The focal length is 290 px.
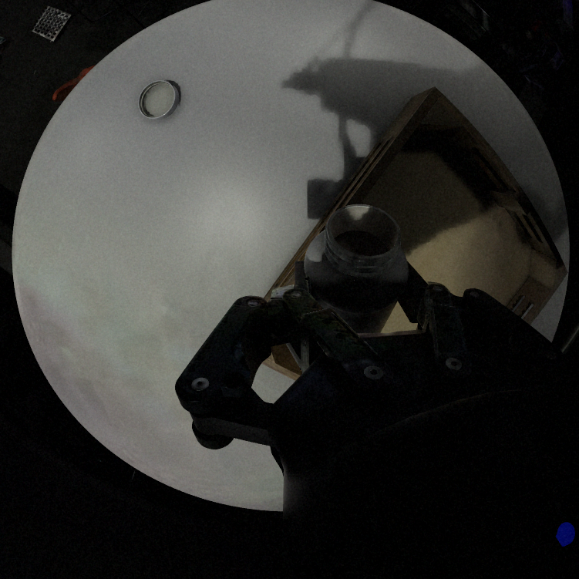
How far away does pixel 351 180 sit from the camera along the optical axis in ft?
0.80

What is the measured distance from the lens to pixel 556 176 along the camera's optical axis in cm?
23.7

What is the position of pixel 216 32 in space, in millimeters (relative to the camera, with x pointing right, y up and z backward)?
(-69, 245, -189)

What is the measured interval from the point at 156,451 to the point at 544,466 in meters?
0.57

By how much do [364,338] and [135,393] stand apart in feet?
1.32

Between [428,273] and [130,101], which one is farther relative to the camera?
[428,273]

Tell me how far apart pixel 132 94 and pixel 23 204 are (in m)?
0.21

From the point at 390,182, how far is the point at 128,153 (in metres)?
0.26

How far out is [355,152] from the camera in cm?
24.3

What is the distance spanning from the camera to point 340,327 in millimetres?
93

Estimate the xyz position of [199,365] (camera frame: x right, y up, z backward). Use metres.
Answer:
(-0.028, -0.024, -0.084)

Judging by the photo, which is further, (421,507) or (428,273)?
(428,273)

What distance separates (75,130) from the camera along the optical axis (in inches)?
8.64

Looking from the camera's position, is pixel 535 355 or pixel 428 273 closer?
pixel 535 355

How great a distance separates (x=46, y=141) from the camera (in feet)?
0.72

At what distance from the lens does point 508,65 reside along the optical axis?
0.785 feet

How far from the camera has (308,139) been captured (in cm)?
23.9
